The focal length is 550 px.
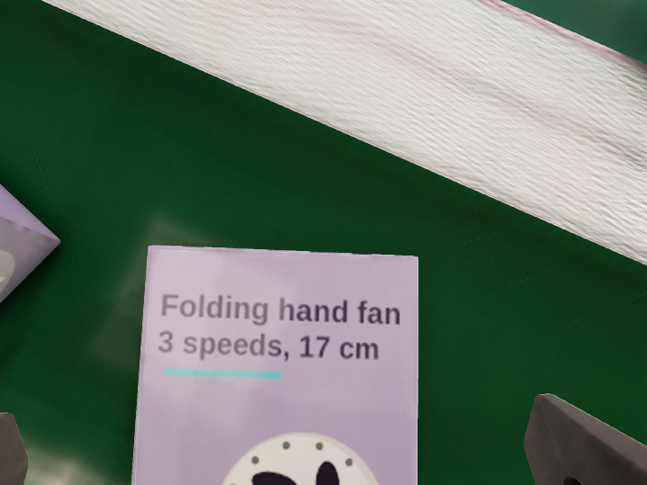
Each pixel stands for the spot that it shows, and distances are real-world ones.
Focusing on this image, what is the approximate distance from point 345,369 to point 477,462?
101 mm

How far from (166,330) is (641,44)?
0.797ft

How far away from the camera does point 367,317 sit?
160 mm

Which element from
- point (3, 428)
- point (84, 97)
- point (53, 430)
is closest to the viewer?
point (3, 428)

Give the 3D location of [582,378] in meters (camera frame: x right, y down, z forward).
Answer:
(0.107, 0.056, 0.234)

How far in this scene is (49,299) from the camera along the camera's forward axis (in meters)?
0.215

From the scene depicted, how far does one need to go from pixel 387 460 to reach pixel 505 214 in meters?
0.127

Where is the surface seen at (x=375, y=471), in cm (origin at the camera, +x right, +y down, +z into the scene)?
(1.4, 6.4, 15.4)

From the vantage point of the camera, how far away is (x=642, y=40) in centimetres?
26.0

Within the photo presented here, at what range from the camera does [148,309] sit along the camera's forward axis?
6.06 inches

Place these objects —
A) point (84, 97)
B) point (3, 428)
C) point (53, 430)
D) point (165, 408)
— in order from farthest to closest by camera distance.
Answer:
point (84, 97) > point (53, 430) > point (165, 408) > point (3, 428)

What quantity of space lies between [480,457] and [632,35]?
19.8 cm

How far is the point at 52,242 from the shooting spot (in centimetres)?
21.0

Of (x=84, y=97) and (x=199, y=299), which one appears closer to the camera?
(x=199, y=299)

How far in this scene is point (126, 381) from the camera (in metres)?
0.213

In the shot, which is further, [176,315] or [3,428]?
[176,315]

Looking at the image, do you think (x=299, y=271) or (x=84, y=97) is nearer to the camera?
(x=299, y=271)

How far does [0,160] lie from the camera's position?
0.220m

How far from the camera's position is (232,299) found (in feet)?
0.515

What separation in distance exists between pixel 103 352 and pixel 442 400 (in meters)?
0.137

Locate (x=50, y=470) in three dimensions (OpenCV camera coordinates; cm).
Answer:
(-10.5, 8.8, 20.5)

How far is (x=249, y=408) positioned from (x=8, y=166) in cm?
14.9

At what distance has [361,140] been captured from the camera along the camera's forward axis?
0.783 feet
